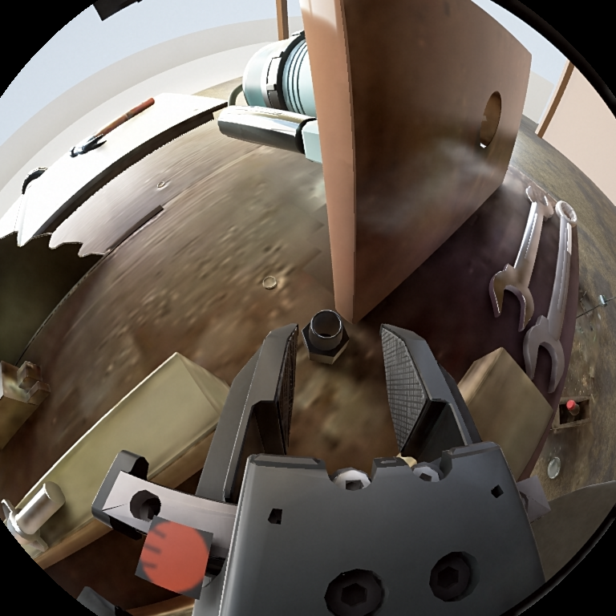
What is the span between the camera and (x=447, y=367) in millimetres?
136

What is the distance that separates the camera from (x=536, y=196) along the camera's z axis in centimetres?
22.1

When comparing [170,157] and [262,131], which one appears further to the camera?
[170,157]

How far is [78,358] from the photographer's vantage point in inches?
5.48

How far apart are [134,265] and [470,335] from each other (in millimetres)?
255

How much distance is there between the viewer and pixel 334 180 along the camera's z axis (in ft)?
0.249

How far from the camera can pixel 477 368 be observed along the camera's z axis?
11.9 cm

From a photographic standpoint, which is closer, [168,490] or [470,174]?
[168,490]

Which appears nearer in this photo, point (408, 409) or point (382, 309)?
point (408, 409)

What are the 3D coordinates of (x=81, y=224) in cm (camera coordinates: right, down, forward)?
(-26.5, -9.7, 20.6)

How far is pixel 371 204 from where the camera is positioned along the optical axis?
3.28 inches

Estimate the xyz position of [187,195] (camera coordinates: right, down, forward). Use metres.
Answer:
(-0.114, -0.106, 0.208)

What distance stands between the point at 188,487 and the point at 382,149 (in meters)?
0.179

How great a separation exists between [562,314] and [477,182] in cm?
13.2

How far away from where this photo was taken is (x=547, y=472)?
0.688 m

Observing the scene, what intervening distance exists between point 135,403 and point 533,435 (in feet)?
0.602

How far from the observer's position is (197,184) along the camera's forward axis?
21.5 cm

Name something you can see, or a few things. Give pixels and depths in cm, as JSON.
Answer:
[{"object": "dark hex fitting", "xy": [338, 341], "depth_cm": 12.3}, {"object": "machine table", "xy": [45, 194], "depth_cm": 30.3}, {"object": "combination wrench", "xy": [553, 325], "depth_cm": 13.6}, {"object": "open end wrench", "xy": [514, 281], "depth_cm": 15.3}]
